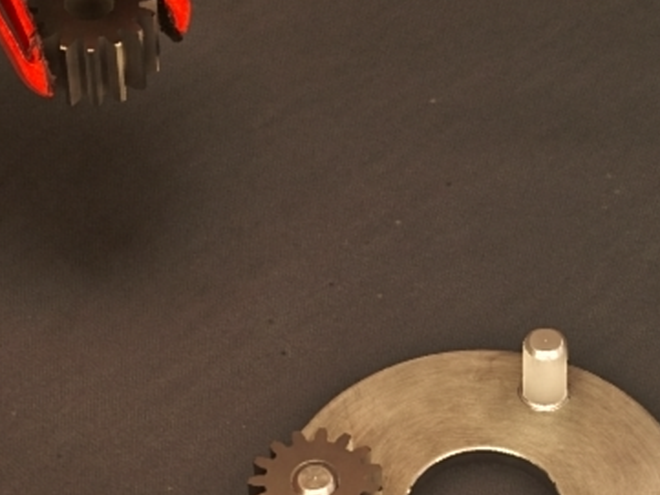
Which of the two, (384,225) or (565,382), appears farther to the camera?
(384,225)

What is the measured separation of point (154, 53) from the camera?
81.5cm

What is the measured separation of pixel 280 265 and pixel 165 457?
94 millimetres

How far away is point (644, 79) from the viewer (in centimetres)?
97.7

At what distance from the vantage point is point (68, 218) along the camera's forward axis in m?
0.94

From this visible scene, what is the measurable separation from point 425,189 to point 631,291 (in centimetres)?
9.0

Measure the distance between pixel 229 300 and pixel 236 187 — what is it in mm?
57

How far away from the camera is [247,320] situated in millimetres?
900

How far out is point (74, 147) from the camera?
96.5cm

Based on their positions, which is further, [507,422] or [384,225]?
[384,225]

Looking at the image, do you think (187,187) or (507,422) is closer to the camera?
(507,422)

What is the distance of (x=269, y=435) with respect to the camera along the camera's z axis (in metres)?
0.86

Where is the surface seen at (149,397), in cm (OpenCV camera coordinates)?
(-6.2, 5.1, 87.7)

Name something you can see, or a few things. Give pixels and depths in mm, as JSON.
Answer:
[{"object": "metal gear", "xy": [103, 17], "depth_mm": 802}]

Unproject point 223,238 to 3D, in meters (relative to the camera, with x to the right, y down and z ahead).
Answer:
(-0.038, -0.003, 0.928)

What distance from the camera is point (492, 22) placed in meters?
1.00

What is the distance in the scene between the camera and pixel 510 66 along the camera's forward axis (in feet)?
3.23

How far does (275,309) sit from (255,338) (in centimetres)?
1.5
